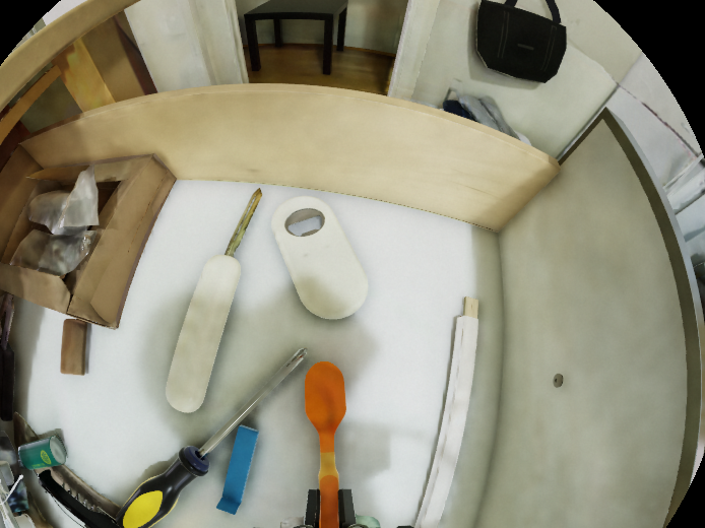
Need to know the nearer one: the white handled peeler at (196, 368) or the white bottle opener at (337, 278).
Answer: The white handled peeler.
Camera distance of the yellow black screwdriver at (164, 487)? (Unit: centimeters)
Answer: About 13.2 centimeters.
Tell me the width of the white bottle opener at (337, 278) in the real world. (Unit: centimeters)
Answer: About 4.8 centimeters.
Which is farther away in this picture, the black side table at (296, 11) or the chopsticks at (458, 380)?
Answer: The black side table.
